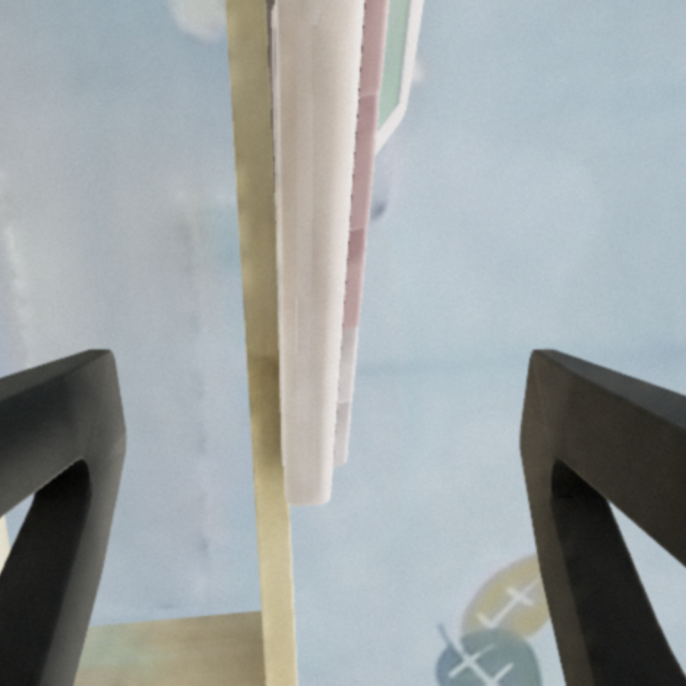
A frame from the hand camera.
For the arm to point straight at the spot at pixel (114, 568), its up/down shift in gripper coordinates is 0.18 m down.
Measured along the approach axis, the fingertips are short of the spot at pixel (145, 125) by 0.18 m.
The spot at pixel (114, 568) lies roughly 0.25 m from the fingertips.
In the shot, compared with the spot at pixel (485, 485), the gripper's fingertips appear higher.
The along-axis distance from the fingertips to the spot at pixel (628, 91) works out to 0.20 m.
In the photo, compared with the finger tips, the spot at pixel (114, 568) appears lower.
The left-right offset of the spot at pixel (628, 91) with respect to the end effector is 0.10 m to the right.
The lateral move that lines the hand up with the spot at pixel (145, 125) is 0.06 m to the left.
